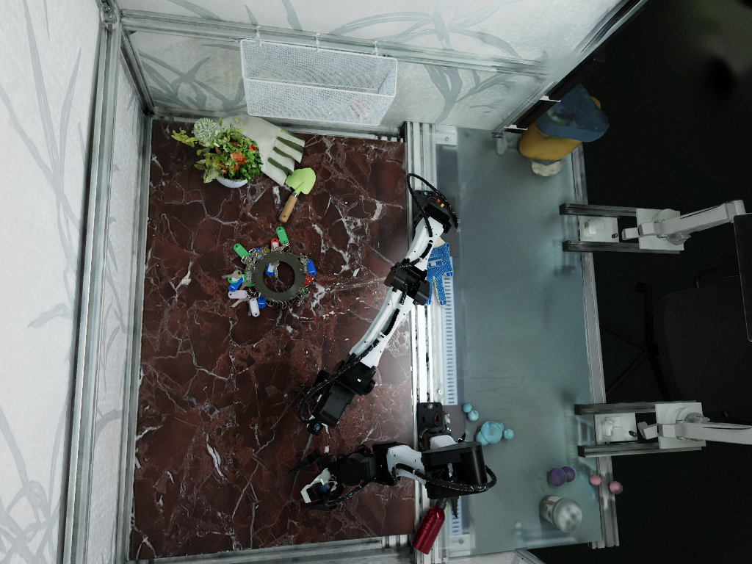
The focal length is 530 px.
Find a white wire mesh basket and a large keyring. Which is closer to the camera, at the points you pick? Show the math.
White wire mesh basket: at (383, 111), depth ~ 127.2 cm
Large keyring: at (272, 264), depth ~ 142.8 cm
Compare the depths: 127.2 < 142.8
Answer: white wire mesh basket
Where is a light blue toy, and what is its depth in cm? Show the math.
Location: (493, 432)
Edge pixels: (476, 435), (510, 428)
Span in pixels = sqrt((510 - 476)**2 + (435 - 428)**2) = 35 px
Real span ~ 10.0 cm
Depth = focal length * real span / span in pixels = 530 * 10.0 / 35 = 151.4 cm
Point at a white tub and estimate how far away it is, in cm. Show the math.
Location: (568, 510)
Edge pixels: (554, 524), (567, 498)
Span in pixels = sqrt((567 - 554)**2 + (524 - 498)**2) = 29 px
Real span ~ 7.7 cm
Depth = focal length * real span / span in pixels = 530 * 7.7 / 29 = 140.7 cm
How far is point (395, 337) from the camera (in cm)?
148.3
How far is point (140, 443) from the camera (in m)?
1.289
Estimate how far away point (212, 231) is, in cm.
141.1
